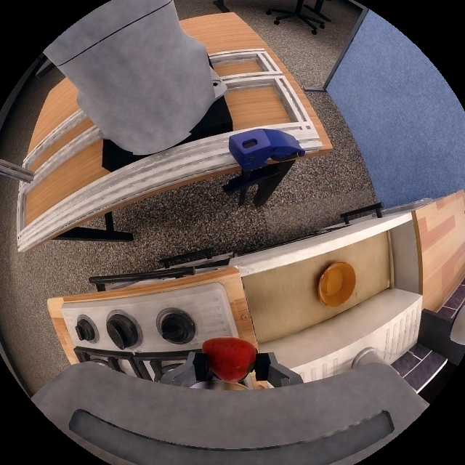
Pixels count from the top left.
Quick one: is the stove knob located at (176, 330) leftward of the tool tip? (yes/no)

yes

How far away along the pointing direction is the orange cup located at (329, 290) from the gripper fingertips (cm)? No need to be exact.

16

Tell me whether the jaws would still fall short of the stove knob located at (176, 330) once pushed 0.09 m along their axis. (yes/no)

no

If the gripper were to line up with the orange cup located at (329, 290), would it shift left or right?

right

